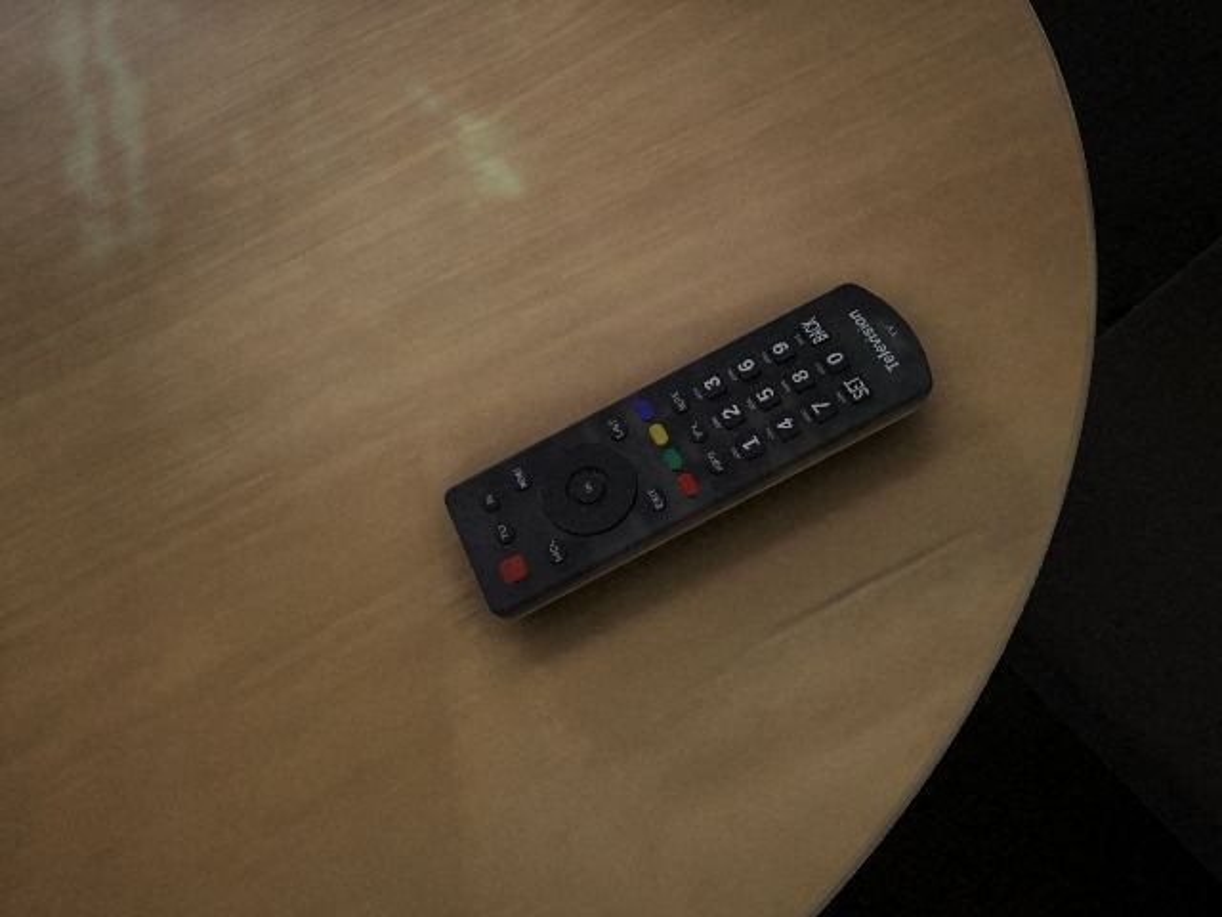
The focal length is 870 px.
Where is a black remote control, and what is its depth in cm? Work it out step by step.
Pixel: (531, 532)
Endpoints: (469, 561), (912, 329)
Apparent span = sqrt((912 - 469)^2 + (561 - 329)^2) = 500 px
Actual span ≈ 15.9 cm
Distance = focal length * actual span / apparent span = 870 * 15.9 / 500 = 27.7 cm
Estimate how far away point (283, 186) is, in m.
0.39
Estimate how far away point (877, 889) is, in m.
0.84
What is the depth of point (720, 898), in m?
0.24
